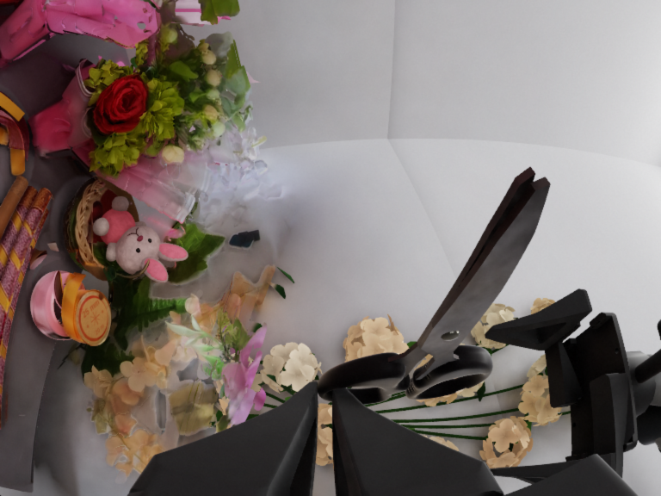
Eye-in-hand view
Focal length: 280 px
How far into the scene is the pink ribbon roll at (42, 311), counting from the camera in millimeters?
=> 173 millimeters
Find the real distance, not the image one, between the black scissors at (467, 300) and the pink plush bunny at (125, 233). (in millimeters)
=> 385 millimeters
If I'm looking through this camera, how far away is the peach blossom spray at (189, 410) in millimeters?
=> 239 millimeters
